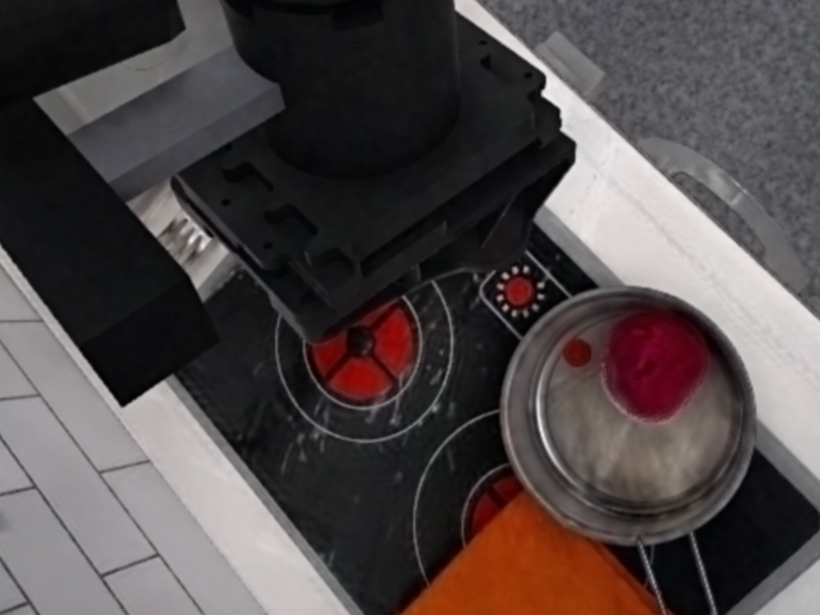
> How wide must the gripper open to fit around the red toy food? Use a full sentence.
A gripper closing on the red toy food needs an opening of about 4.2 centimeters.
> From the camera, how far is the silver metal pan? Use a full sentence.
In this image, the depth of the silver metal pan is roughly 38.9 centimeters.
